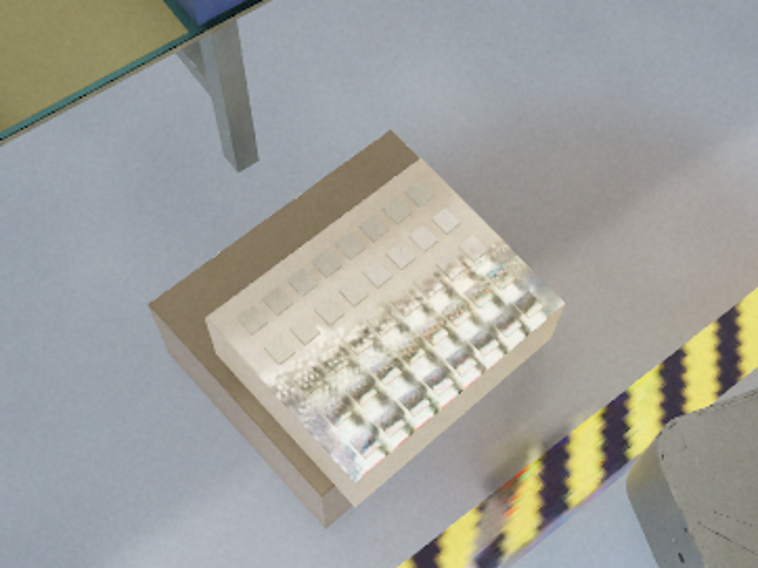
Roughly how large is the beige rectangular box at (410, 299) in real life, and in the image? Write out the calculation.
True size: about 36.6 cm
Edge pixels: (274, 418), (491, 229)
Apparent size = sqrt((491 - 274)^2 + (418 - 229)^2) = 288 px
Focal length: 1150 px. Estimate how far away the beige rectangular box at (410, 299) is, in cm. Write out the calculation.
Depth = focal length * true size / apparent size = 1150 * 36.6 / 288 = 146.1 cm
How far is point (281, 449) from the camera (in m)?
1.485
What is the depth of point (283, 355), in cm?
139.7
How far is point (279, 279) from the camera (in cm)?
144.0
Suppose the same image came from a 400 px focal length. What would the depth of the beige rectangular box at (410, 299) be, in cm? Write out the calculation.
Depth = focal length * true size / apparent size = 400 * 36.6 / 288 = 50.8 cm
